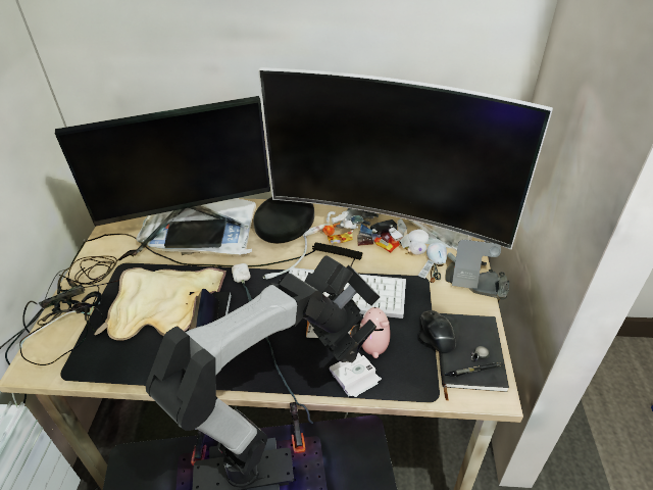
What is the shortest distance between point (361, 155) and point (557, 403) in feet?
2.84

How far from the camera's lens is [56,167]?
1712 millimetres

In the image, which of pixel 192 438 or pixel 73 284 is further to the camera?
pixel 73 284

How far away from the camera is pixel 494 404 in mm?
1189

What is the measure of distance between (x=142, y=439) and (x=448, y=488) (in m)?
1.11

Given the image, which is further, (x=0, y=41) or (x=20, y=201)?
(x=20, y=201)

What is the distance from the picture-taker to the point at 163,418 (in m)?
2.01

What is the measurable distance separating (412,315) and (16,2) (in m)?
1.41

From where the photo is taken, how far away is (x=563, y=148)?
4.333 ft

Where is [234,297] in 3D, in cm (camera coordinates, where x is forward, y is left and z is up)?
(144.1, 25.2, -14.3)

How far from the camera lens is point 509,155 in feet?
4.18

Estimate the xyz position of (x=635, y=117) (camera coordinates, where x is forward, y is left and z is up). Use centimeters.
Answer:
(97.5, -57.0, 23.5)

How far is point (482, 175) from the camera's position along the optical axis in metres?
1.34

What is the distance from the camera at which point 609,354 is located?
7.176 feet

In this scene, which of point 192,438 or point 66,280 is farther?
point 66,280

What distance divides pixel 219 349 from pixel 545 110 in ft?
2.88

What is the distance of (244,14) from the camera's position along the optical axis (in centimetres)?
148.2
